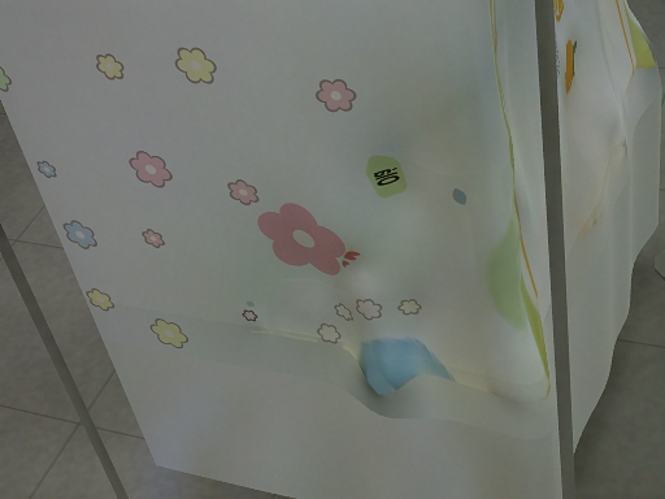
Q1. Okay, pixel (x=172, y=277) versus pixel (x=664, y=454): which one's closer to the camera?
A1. pixel (x=172, y=277)

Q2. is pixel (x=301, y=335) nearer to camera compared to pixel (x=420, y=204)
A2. nope

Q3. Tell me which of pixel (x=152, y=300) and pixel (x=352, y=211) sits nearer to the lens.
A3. pixel (x=352, y=211)

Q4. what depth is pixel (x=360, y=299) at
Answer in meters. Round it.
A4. 2.0 m

